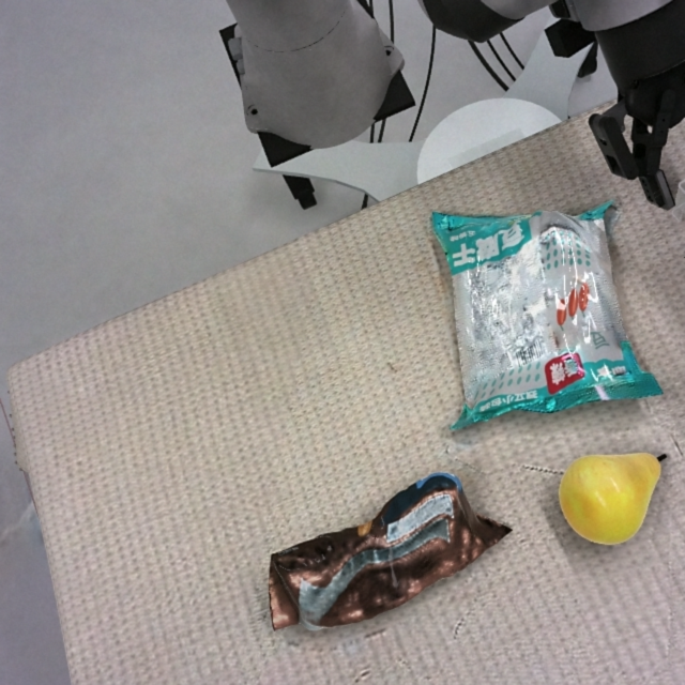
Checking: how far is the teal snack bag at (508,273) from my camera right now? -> ~79.7 cm
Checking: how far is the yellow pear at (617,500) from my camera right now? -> ~67.4 cm
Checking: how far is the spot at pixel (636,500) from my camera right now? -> ~67.8 cm
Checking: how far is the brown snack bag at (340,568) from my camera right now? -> ~70.9 cm
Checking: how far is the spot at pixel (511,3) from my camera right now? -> ~57.0 cm
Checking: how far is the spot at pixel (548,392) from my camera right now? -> ~75.1 cm
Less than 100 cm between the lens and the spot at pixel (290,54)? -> yes
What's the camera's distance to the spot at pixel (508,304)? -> ~79.2 cm
